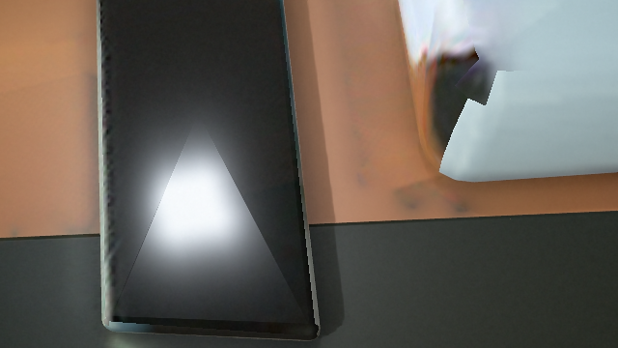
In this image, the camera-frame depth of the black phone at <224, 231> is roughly 326 mm.
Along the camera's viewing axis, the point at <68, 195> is 338 mm out.
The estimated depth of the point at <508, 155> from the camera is 340 mm.
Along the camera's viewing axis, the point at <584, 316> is 331 mm out.
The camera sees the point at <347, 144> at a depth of 358 mm.
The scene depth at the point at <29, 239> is 328 mm.
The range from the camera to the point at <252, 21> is 371 mm.
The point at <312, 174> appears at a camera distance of 350 mm.
